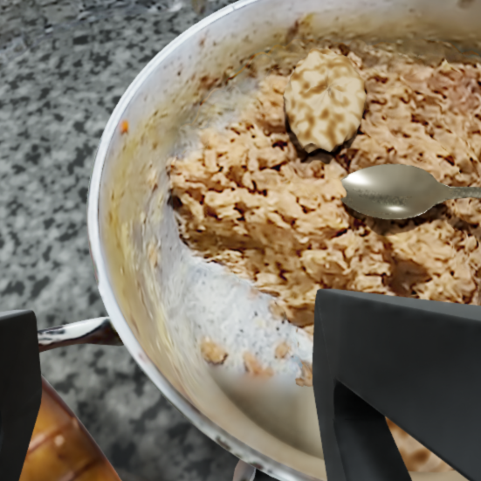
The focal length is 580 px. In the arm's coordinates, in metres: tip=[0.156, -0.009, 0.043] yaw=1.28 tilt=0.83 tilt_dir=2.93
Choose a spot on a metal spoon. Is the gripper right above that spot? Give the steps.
Metal spoon: at (369, 186)
Where the gripper would land: (219, 433)
Gap right in the image ~ 0.053 m
Gap up in the image ~ 0.089 m
Image right, in the arm's axes = (cos(yaw), sin(yaw)) = (cos(1.28), sin(1.28)) = (0.287, 0.958)
Image up, in the arm's axes = (-sin(yaw), cos(yaw)) = (-0.958, 0.287)
Move = gap right * image right + gap up * image up = 0.053 * (0.287, 0.958) + 0.089 * (-0.958, 0.287) = (-0.070, 0.076) m
Target = tip + move = (0.156, -0.009) + (-0.070, 0.076) = (0.086, 0.067) m
Length of the move = sqrt((-0.070)**2 + 0.076**2) = 0.103 m
Lined up (within 0.02 m)? 0.103 >= 0.02, so no
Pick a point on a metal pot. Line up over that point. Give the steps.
Metal pot: at (154, 308)
Where the gripper would land: (219, 433)
Gap right in the image ~ -0.025 m
Gap up in the image ~ 0.047 m
Image right, in the arm's axes = (cos(yaw), sin(yaw)) = (cos(1.28), sin(1.28)) = (0.287, 0.958)
Image up, in the arm's axes = (-sin(yaw), cos(yaw)) = (-0.958, 0.287)
Move = gap right * image right + gap up * image up = -0.025 * (0.287, 0.958) + 0.047 * (-0.958, 0.287) = (-0.052, -0.010) m
Target = tip + move = (0.156, -0.009) + (-0.052, -0.010) = (0.104, -0.019) m
Length of the move = sqrt((-0.052)**2 + (-0.010)**2) = 0.053 m
Already lined up (within 0.02 m)? 0.053 >= 0.02, so no
